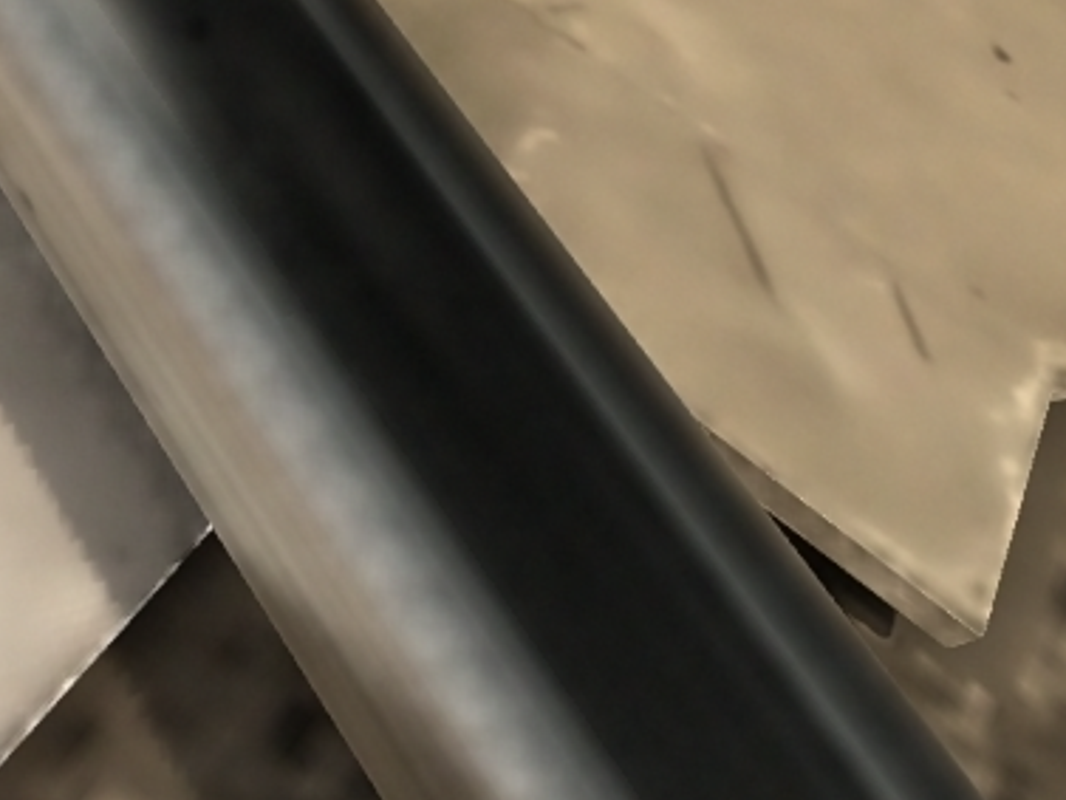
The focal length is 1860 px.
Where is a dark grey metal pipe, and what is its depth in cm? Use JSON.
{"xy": [713, 713], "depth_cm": 17.9}
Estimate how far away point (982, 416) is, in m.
0.30
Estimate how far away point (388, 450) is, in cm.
19.2
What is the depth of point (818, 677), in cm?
18.4
